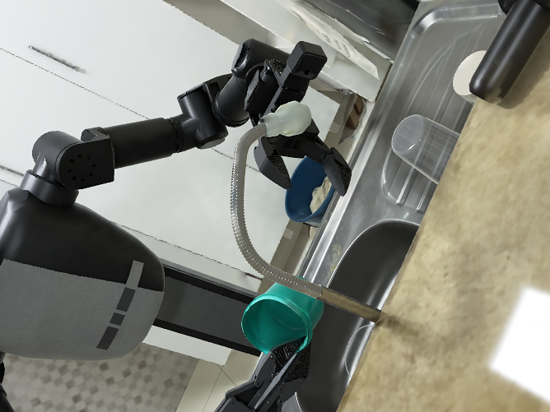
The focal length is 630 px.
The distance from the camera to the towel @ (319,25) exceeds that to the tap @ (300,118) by 1.11 m.
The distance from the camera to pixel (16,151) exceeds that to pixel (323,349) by 0.93 m.
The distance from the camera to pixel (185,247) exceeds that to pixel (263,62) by 1.34 m.
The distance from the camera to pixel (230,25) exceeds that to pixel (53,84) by 0.53 m.
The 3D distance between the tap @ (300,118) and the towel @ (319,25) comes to 1.19 m.
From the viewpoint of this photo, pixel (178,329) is 1.55 m away.
